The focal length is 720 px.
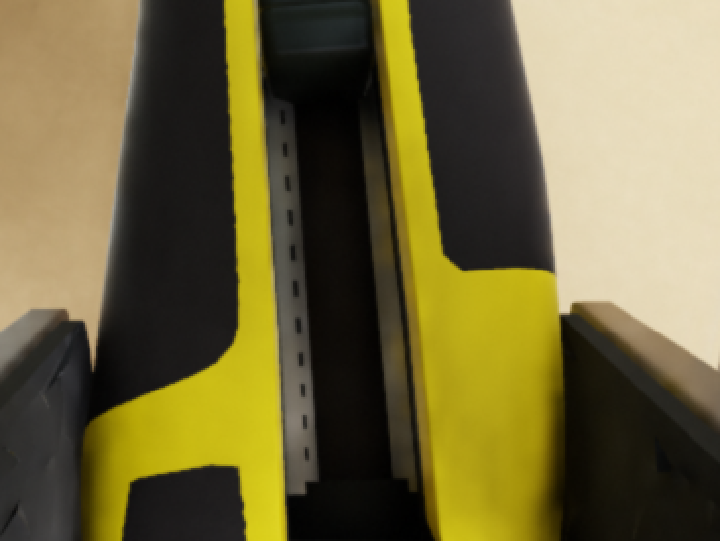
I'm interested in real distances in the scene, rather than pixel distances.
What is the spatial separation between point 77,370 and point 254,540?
0.02 meters

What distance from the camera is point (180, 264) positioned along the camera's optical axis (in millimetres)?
67

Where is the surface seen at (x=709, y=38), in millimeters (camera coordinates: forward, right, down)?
(171, 75, -50)

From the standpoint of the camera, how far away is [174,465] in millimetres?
61

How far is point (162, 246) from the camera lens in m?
0.07

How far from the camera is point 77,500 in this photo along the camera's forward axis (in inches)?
2.62

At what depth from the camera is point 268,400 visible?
0.206 feet

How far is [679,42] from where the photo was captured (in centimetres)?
17.0

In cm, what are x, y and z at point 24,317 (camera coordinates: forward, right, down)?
(6.9, -3.4, 0.5)

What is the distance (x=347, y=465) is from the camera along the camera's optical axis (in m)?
0.07

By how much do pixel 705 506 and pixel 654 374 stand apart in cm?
1.4

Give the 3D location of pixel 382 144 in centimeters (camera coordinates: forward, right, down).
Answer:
(8.2, 0.2, -1.4)

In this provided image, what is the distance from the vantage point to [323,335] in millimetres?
79

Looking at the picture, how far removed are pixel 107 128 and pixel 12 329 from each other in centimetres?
10.0

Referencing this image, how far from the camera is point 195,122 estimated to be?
0.236 ft

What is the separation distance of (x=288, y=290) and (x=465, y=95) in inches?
1.05
